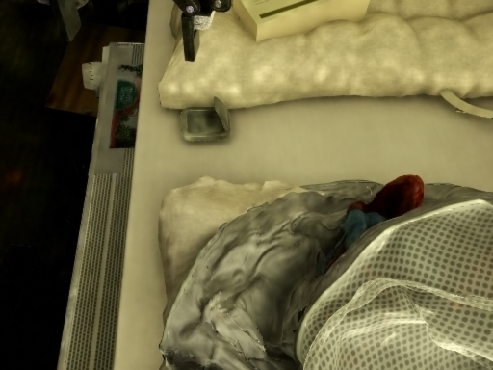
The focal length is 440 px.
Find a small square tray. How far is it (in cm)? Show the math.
Pixel: (191, 117)
Opposite edges: (181, 120), (230, 117)
Span in pixels = √((230 − 181)² + (120 − 117)²) = 49 px
Actual span ≈ 5.2 cm
Depth = focal length × actual span / span in pixels = 440 × 5.2 / 49 = 46.7 cm
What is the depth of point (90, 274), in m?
0.584
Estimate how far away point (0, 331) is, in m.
0.971
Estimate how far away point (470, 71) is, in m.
0.484
